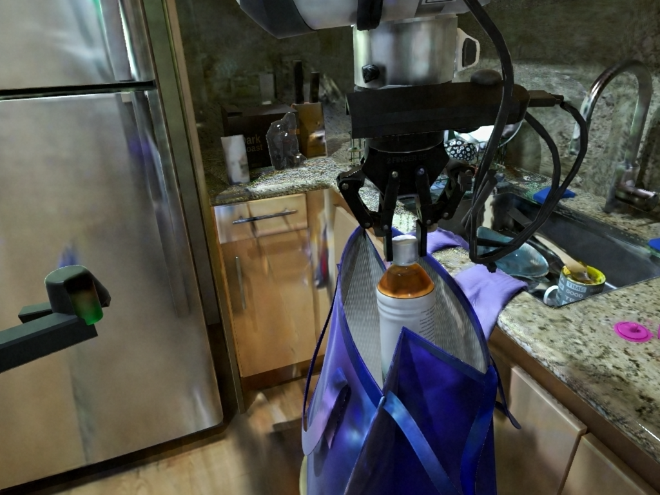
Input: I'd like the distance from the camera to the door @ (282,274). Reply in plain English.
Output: Roughly 1492 millimeters.
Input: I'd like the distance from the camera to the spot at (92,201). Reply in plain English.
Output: Roughly 1057 millimeters.
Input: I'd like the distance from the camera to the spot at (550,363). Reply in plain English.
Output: Roughly 617 millimeters.
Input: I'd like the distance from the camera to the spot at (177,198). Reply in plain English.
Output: Roughly 1148 millimeters.
